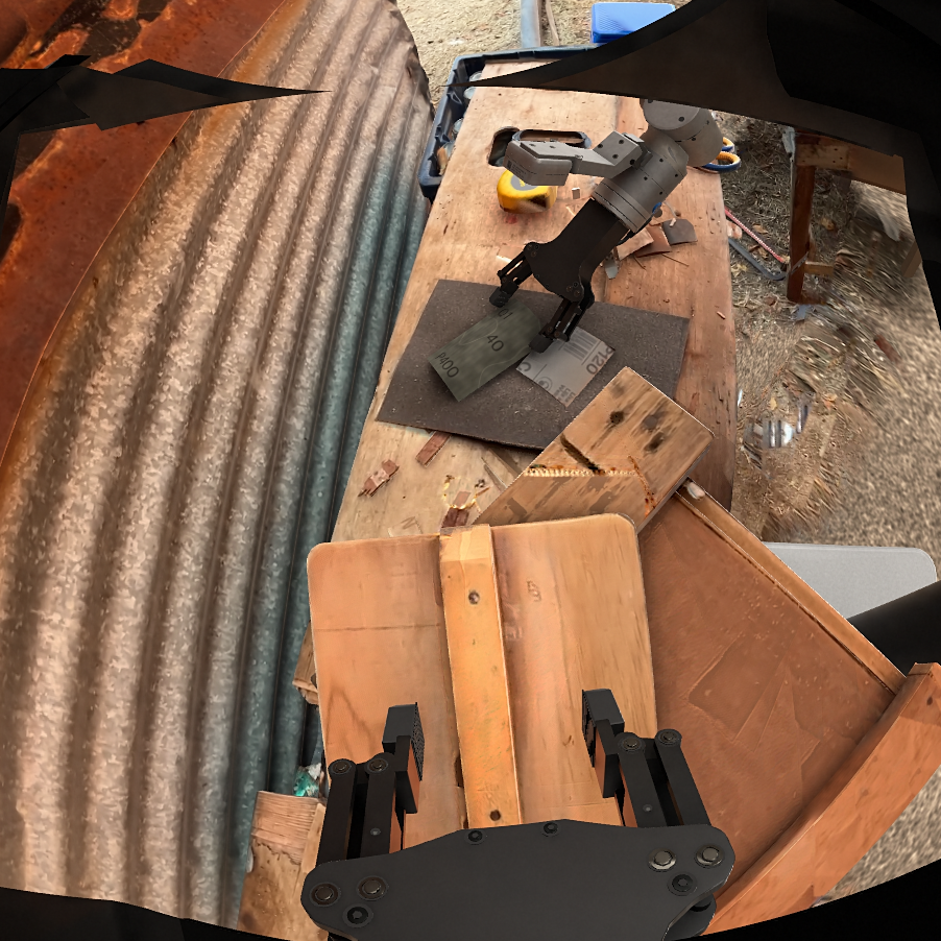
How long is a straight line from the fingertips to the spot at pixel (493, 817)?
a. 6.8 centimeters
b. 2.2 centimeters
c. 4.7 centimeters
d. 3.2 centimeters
a
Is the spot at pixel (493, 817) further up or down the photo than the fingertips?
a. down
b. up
a
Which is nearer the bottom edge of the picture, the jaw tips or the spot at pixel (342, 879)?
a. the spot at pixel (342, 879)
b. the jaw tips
a
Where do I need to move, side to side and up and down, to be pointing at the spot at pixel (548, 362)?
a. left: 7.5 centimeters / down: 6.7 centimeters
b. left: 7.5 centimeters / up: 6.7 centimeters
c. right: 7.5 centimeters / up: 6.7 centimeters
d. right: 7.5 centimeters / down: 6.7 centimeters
c
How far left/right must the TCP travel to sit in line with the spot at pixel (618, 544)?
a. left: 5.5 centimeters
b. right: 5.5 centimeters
b
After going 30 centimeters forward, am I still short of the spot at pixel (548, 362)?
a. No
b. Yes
b
